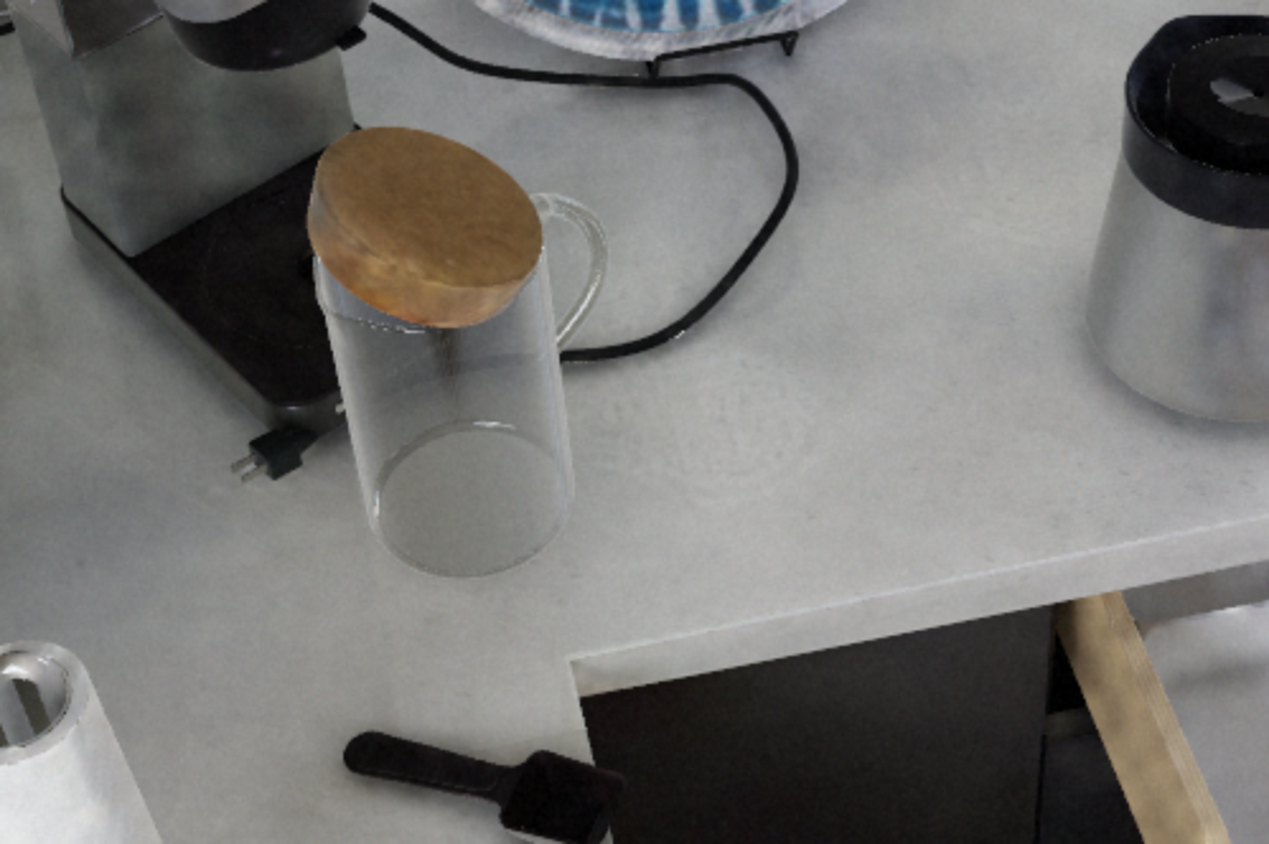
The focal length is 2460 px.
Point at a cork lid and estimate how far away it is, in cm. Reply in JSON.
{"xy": [459, 260], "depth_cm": 114.8}
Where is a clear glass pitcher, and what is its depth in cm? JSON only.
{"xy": [408, 395], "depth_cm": 119.1}
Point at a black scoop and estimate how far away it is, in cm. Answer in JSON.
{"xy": [540, 781], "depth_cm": 118.7}
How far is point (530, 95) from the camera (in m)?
1.575
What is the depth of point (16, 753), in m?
0.882
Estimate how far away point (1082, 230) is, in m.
1.440
